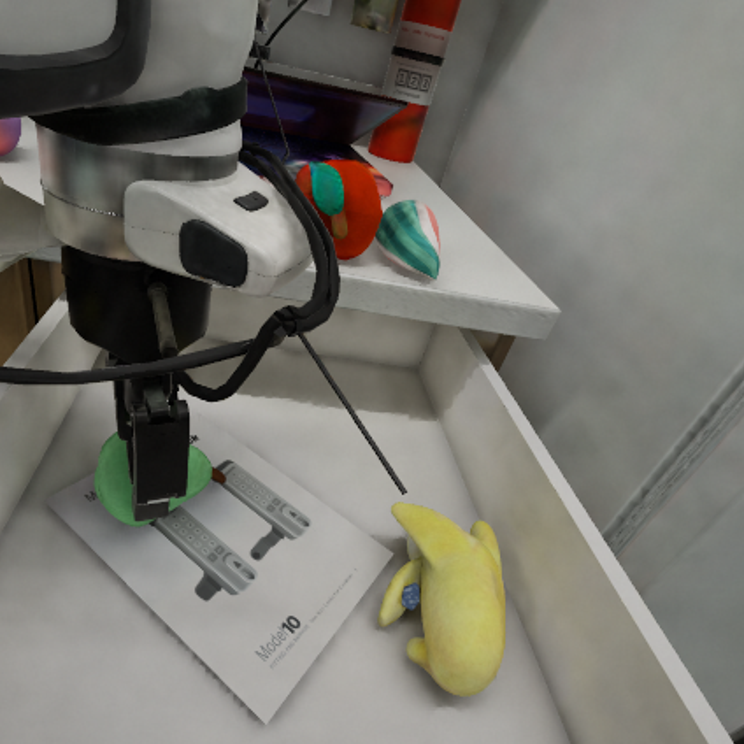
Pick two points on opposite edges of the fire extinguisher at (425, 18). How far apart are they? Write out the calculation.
Real size ≈ 8.1 cm
Edges: (402, 13), (454, 25)
Size in the image = sqrt((454 - 402)^2 + (25 - 13)^2) = 53 px
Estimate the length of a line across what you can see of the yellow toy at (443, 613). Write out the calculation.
Real size ≈ 9.7 cm
Edges: (435, 682), (455, 523)
Size in the image = sqrt((455 - 435)^2 + (682 - 523)^2) = 160 px
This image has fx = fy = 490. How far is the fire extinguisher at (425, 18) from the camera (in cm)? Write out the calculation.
Depth = focal length * real size / size in the image = 490 * 8.1 / 53 = 74.9 cm
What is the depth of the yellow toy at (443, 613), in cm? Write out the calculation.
Depth = focal length * real size / size in the image = 490 * 9.7 / 160 = 29.7 cm
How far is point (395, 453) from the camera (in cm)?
47.9
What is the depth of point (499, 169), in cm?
72.2
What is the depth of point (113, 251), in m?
0.212
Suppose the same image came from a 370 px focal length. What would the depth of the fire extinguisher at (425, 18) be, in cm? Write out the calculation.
Depth = focal length * real size / size in the image = 370 * 8.1 / 53 = 56.5 cm
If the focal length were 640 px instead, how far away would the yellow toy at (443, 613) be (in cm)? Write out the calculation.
Depth = focal length * real size / size in the image = 640 * 9.7 / 160 = 38.8 cm
